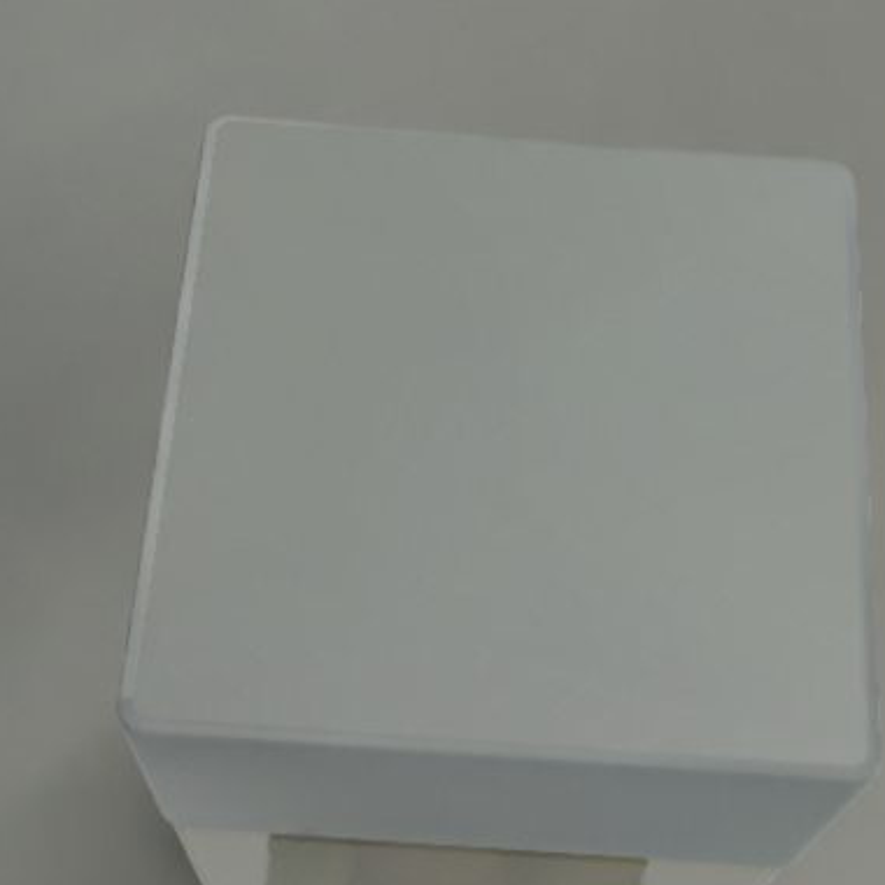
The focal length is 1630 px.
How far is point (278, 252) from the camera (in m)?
0.136
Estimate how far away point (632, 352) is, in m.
0.134
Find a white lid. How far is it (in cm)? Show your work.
Pixel: (529, 473)
Endpoints: (154, 467), (870, 515)
Span in pixels = √((870 - 154)² + (515 - 467)²) = 718 px
True span ≈ 5.6 cm
Depth = focal length · true span / span in pixels = 1630 · 5.6 / 718 = 12.7 cm
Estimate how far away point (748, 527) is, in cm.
12.8
